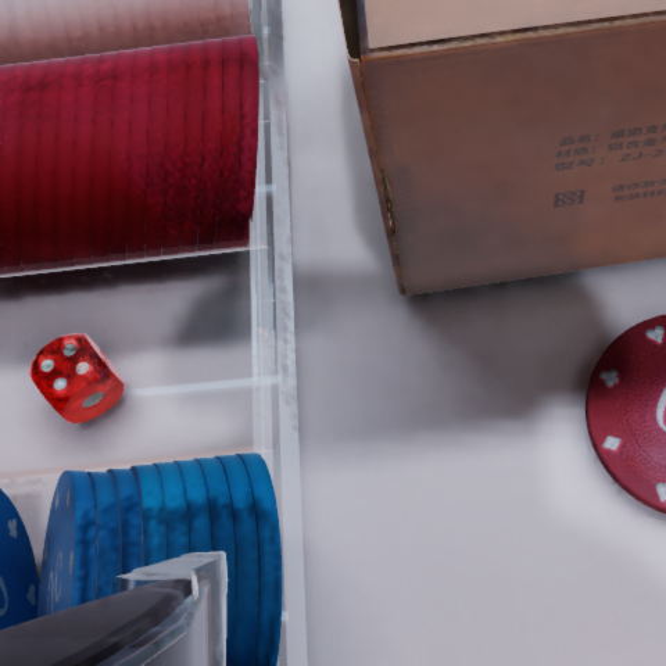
To center on the red die at pixel (79, 375), the arm must translate left.
Aligning the TCP with the blue chip at pixel (77, 536) requires a shift to the left.
The lateral offset of pixel (404, 612) from the gripper fingertips is 1.3 centimeters to the left.
